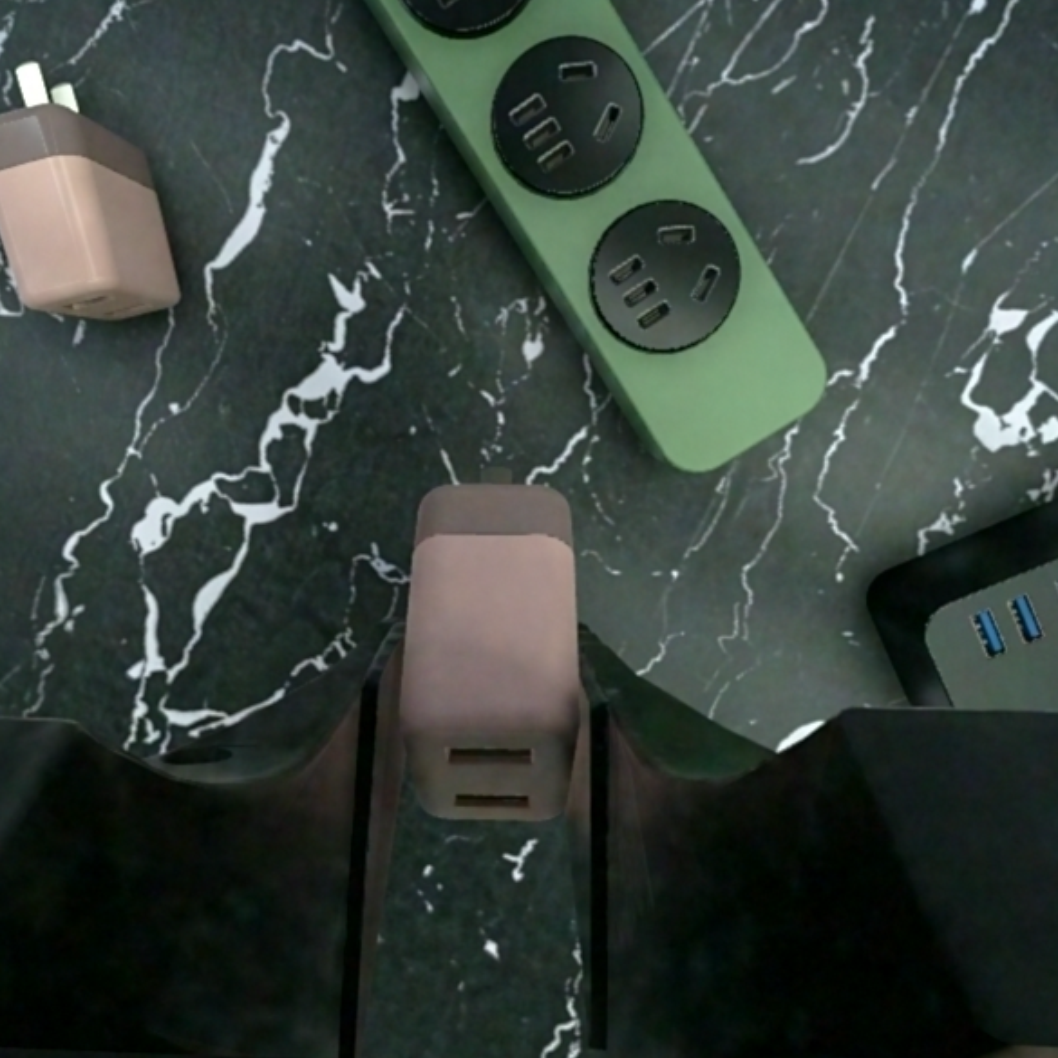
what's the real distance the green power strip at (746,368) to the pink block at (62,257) 0.17 meters.
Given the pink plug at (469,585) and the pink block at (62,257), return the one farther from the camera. The pink block.
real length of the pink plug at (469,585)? 0.06 meters.
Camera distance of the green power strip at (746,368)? 0.17 meters.
